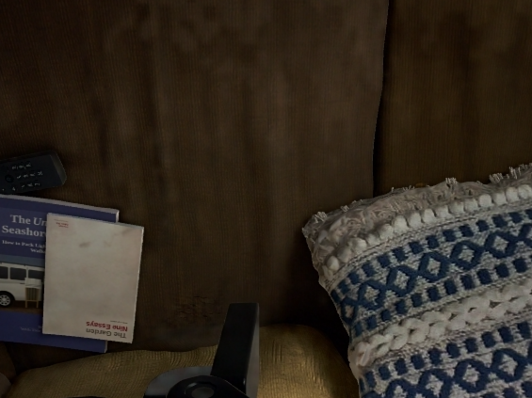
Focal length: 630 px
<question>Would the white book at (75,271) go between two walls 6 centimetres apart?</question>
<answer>nope</answer>
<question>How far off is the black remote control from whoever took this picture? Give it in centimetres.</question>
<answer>78.9</answer>
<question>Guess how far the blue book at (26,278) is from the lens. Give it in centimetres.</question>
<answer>86.2</answer>
